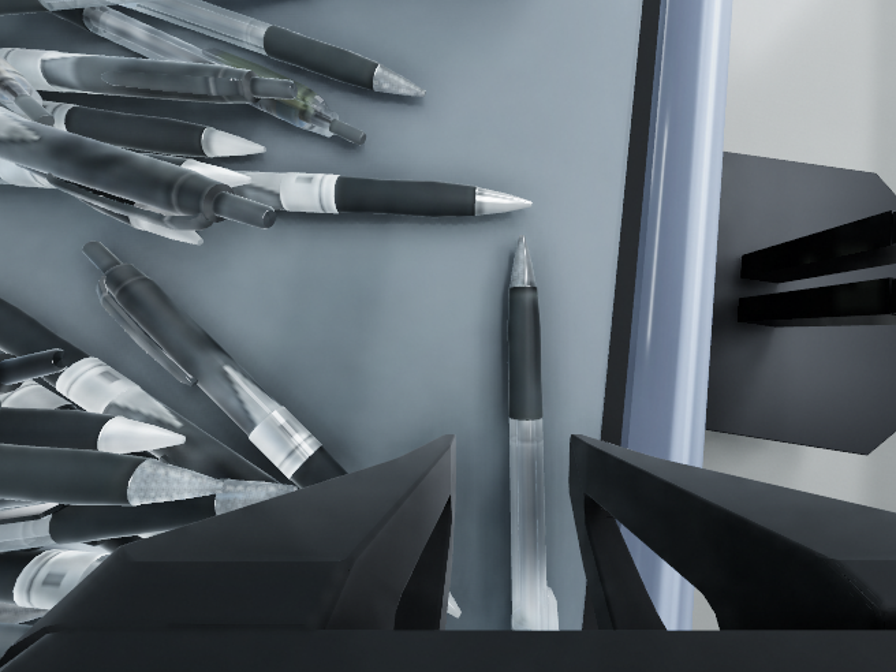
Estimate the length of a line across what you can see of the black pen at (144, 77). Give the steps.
Actual size ≈ 1.1 cm
Edges: (143, 98), (146, 58)
Size in pixels = √((146 − 143)² + (98 − 58)²) = 40 px
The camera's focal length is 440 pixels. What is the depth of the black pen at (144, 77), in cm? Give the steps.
Depth = focal length × actual size ÷ size in pixels = 440 × 1.1 ÷ 40 = 12.1 cm
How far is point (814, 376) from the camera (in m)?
0.912
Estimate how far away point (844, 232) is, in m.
0.677
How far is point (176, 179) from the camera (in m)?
0.088
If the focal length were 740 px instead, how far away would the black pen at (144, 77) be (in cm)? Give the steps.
Depth = focal length × actual size ÷ size in pixels = 740 × 1.1 ÷ 40 = 20.4 cm
